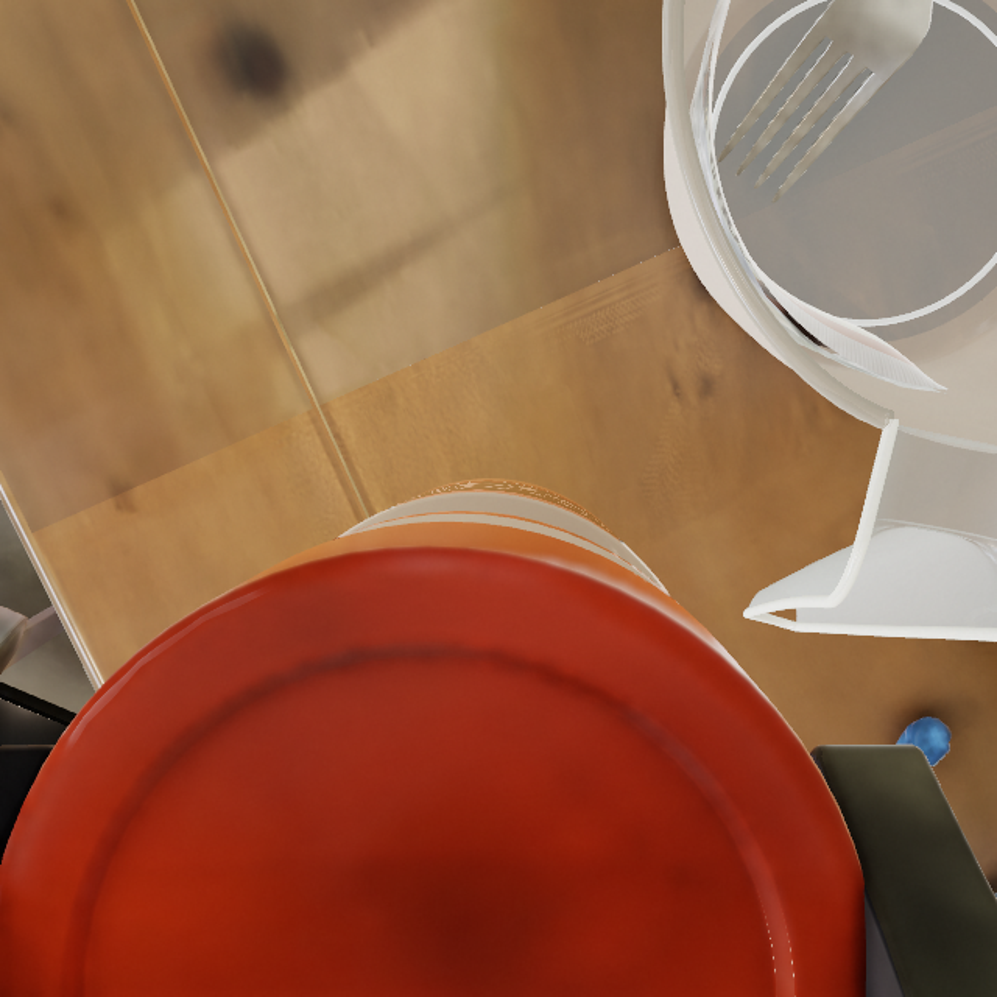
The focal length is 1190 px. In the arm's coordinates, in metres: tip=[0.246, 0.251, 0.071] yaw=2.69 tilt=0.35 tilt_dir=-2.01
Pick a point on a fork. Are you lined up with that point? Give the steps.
Fork: pixel (871, 39)
Spot straight below the gripper: (475, 558)
Offset right in the image: about 0.086 m
Offset up in the image: about 0.102 m
Image right, in the arm's axes = (cos(yaw), sin(yaw)) = (cos(2.69), sin(2.69)) = (-0.900, 0.436)
Image up, in the arm's axes = (-sin(yaw), cos(yaw)) = (-0.436, -0.900)
Move = offset right * image right + offset up * image up = 0.086 * (-0.900, 0.436) + 0.102 * (-0.436, -0.900) = (-0.122, -0.054) m
Target = tip + move = (0.246, 0.251) + (-0.122, -0.054) = (0.124, 0.197) m
Length of the move = sqrt((-0.122)^2 + (-0.054)^2) = 0.133 m
Lined up (within 0.02 m)? 0.133 >= 0.02, so no
